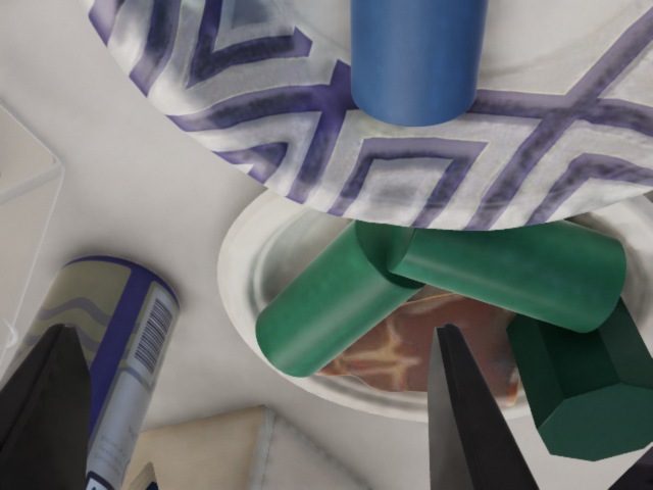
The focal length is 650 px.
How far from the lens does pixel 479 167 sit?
0.158 meters

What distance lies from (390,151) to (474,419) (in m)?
0.100

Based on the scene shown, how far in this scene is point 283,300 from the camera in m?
0.217

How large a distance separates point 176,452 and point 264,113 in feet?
0.767

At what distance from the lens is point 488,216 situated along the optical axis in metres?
0.158

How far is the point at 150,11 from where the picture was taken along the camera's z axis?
0.129m

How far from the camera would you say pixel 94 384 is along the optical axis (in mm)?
211

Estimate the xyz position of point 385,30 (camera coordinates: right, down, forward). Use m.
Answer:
(0.012, -0.043, 0.132)

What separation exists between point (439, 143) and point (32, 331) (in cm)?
15.5

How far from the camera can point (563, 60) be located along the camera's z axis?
15.7 cm

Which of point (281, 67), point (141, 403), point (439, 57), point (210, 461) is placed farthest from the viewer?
point (210, 461)

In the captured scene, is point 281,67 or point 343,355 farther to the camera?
point 343,355

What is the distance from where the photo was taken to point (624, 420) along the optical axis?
19.0 centimetres

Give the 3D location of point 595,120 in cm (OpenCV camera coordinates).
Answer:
(6.2, -2.8, 15.0)

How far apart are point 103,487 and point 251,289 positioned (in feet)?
0.254

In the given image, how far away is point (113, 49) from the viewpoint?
5.17 inches

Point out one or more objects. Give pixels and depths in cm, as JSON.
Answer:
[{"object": "green cylinder", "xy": [338, 299], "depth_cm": 19.8}]

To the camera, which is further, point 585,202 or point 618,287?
point 618,287
